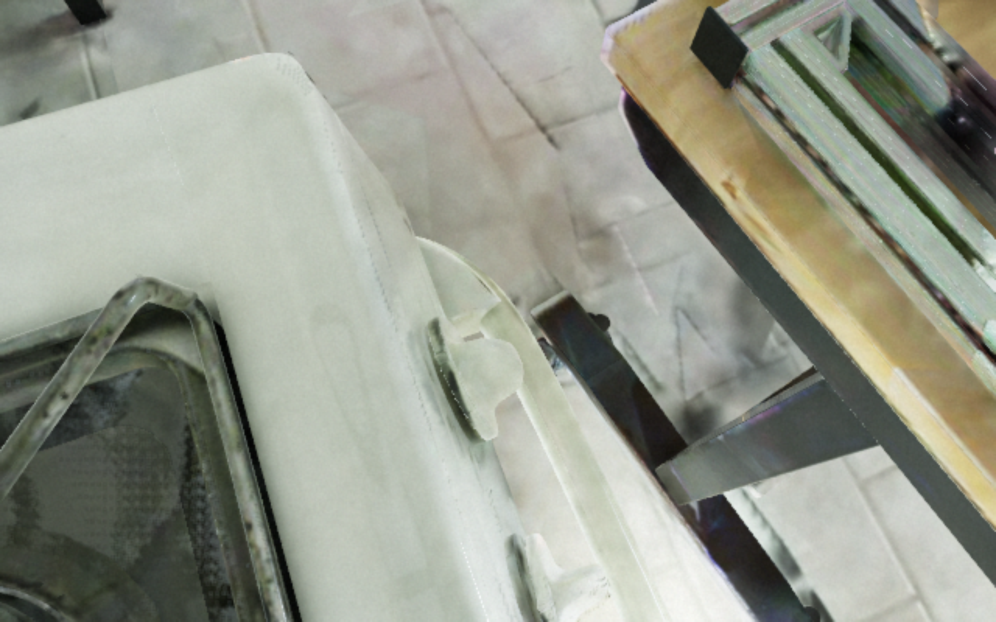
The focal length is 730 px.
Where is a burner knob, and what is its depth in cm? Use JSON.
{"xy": [490, 361], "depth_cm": 27.5}
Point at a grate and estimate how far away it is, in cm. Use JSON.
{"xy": [170, 294], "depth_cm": 21.3}
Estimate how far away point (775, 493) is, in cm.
111.3
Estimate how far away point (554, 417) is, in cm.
35.0
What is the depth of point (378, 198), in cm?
30.9
